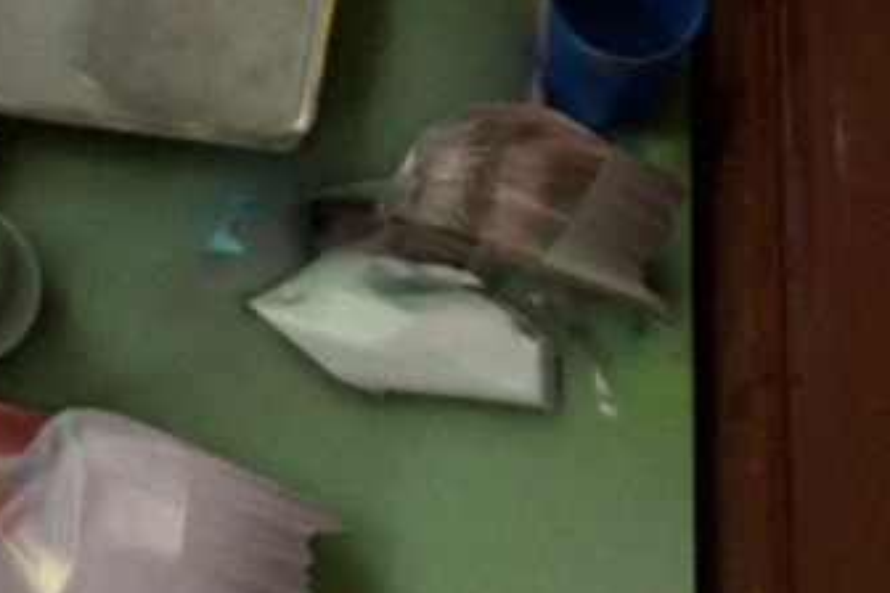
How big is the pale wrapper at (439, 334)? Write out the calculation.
Actual size ≈ 16.5 cm
Endpoints: (247, 301), (555, 354)
Size in the image = √((555 − 247)² + (354 − 301)²) = 313 px
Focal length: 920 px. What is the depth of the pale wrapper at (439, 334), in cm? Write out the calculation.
Distance from the camera = focal length × actual size ÷ size in the image = 920 × 16.5 ÷ 313 = 48.5 cm
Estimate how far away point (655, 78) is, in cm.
47.9
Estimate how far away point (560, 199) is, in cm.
44.6
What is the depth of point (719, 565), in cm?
52.9
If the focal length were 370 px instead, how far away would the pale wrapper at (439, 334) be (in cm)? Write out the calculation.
Distance from the camera = focal length × actual size ÷ size in the image = 370 × 16.5 ÷ 313 = 19.5 cm
